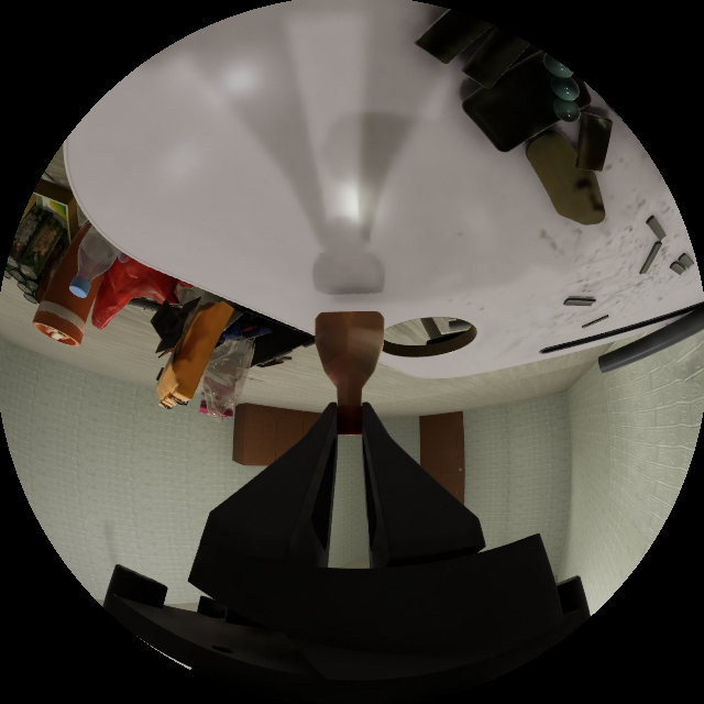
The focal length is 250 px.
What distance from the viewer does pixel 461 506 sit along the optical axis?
41 mm

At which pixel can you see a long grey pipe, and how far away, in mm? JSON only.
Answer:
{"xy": [625, 353], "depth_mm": 177}

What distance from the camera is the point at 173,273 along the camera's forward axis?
0.10 meters

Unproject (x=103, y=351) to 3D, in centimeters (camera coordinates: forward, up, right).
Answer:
(99.8, 0.4, -158.4)

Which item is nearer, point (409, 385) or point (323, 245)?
point (323, 245)

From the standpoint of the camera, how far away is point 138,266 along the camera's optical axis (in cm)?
31.5

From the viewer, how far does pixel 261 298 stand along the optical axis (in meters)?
0.13

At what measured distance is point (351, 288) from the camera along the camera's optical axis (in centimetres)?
12.3

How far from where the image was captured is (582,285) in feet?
0.32

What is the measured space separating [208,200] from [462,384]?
180.0 centimetres

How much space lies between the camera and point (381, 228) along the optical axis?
0.275 ft

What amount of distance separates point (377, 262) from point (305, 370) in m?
1.19

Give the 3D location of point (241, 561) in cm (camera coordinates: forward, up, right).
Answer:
(2.9, -3.7, -2.0)

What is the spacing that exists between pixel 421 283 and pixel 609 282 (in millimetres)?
131

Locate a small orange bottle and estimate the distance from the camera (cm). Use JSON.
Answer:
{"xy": [350, 336], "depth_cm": 11.3}

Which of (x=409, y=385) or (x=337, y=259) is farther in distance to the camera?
(x=409, y=385)

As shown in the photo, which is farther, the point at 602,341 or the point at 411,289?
the point at 602,341

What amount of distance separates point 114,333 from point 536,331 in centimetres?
139.6

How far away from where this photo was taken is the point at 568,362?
3.809 feet
